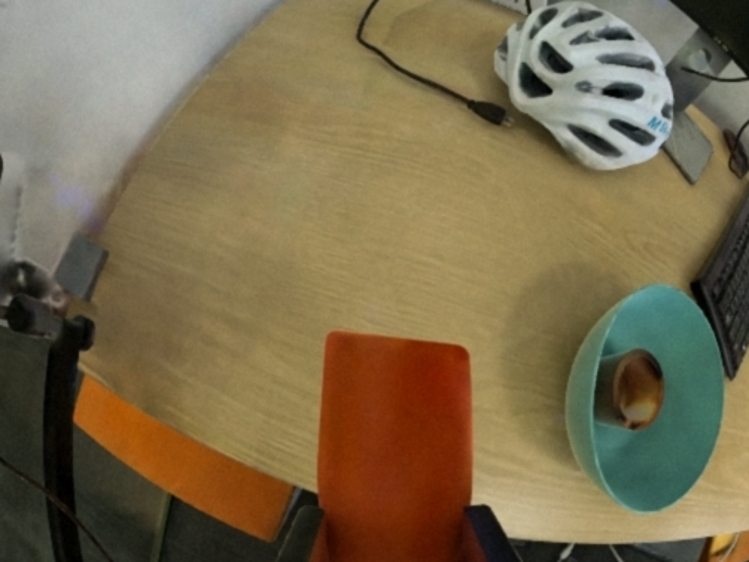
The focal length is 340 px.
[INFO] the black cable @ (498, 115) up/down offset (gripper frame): Up by 25.9 centimetres.
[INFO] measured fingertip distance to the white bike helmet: 34.0 centimetres.
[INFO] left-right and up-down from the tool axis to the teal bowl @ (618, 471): Right by 19.5 centimetres; down by 7.4 centimetres.
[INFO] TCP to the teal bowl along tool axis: 15.5 centimetres.
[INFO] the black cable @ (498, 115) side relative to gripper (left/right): Right.
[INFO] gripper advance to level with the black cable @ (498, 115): 20.9 centimetres.
